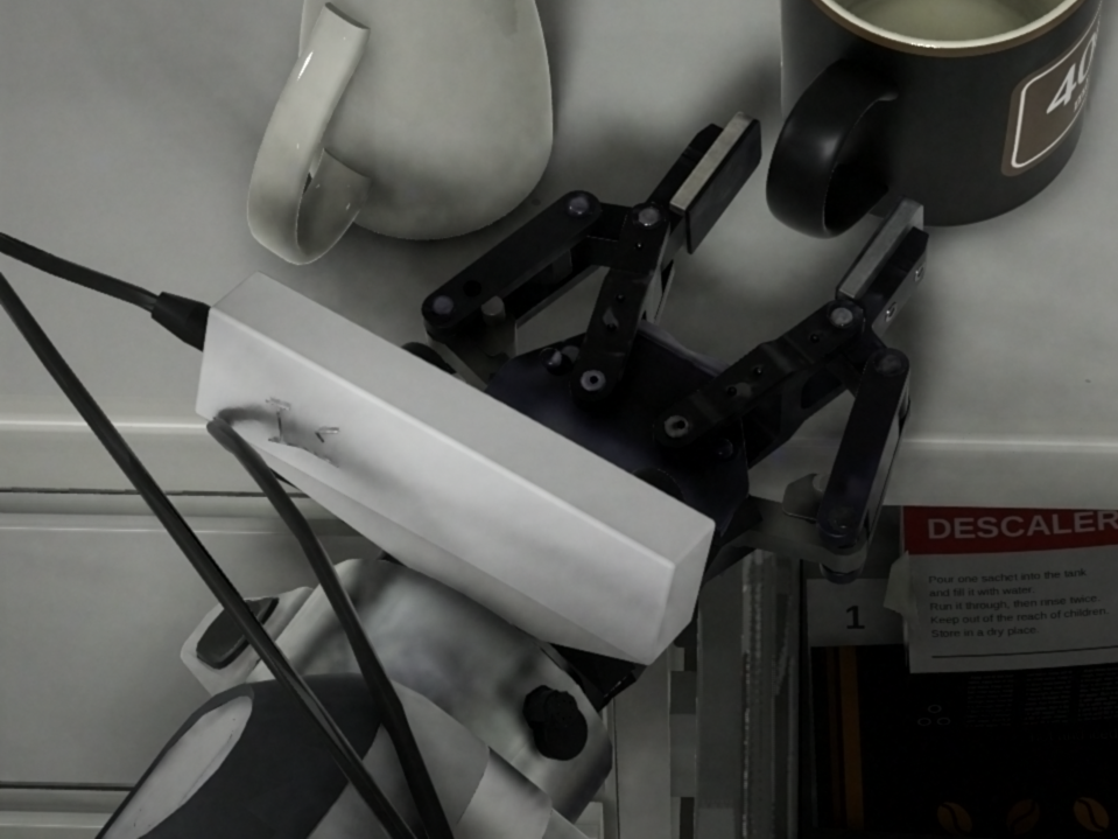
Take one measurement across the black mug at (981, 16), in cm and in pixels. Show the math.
Physical span ≈ 8.7 cm
Opposite edges: (779, 7), (1099, 22)
Span in the image = sqrt((1099 - 779)^2 + (22 - 7)^2) = 320 px
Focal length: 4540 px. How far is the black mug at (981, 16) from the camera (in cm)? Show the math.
Distance from the camera = focal length * physical span / span in the image = 4540 * 8.7 / 320 = 123.4 cm
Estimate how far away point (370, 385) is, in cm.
107.8
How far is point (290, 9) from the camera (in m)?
1.33
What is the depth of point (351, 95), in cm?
123.7
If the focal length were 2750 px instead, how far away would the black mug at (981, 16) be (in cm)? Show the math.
Distance from the camera = focal length * physical span / span in the image = 2750 * 8.7 / 320 = 74.8 cm
